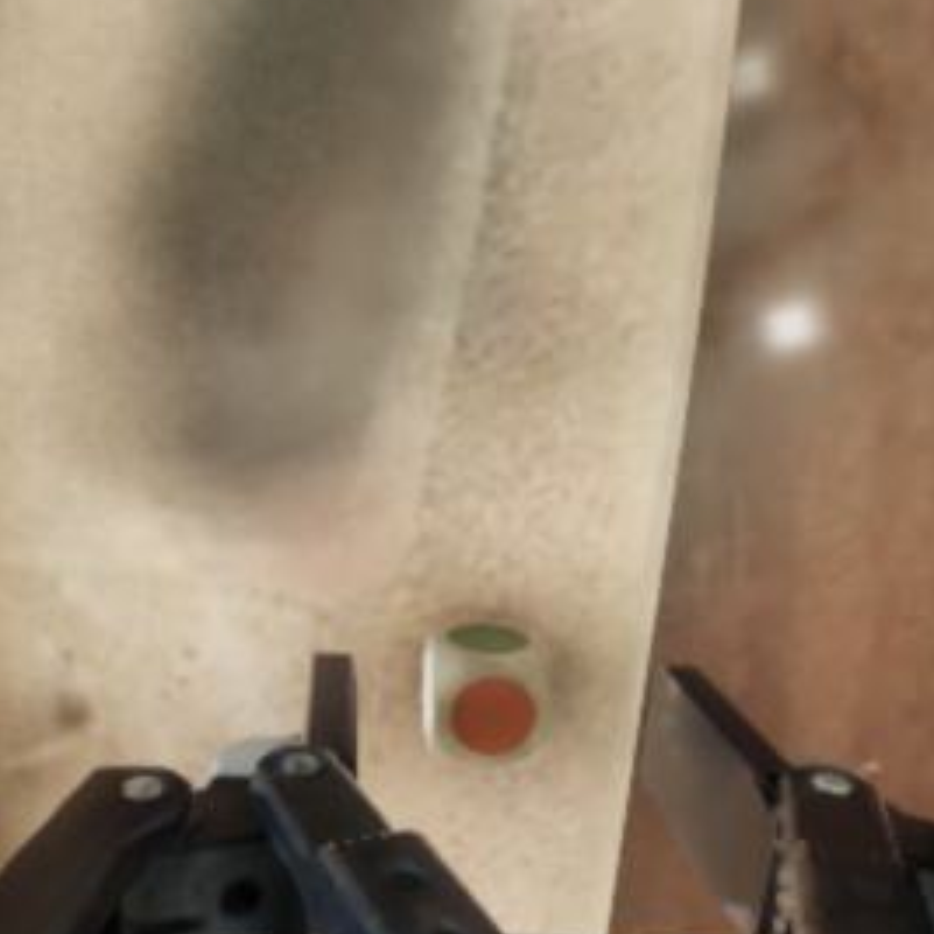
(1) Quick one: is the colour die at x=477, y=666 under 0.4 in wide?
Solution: No
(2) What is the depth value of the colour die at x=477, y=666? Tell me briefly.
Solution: The range from the camera to the colour die at x=477, y=666 is 17 cm.
